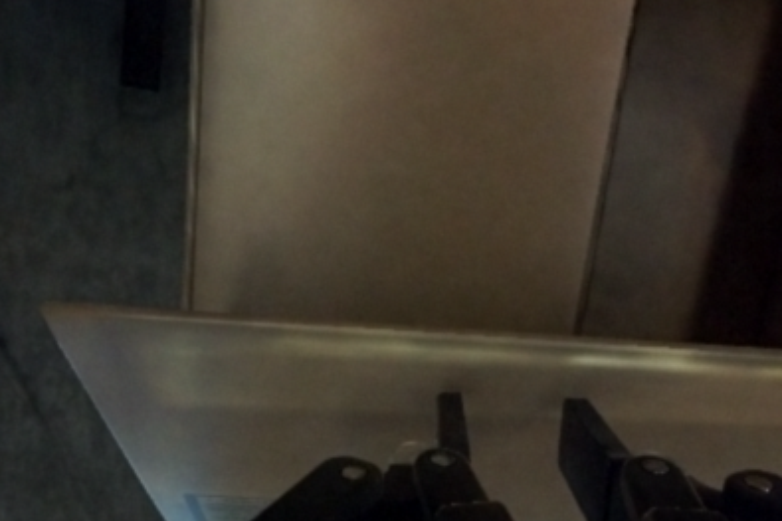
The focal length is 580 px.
The alignment correction needed for the point at 347,2 in the gripper's frame is 5.3 centimetres to the left and 13.4 centimetres up.
Aiming the tool tip at the point at 351,278 without moving forward requires 5.4 centimetres to the left and 2.4 centimetres up.
For the fingertips to be even with the point at 351,278, the arm must advance 9.4 centimetres.
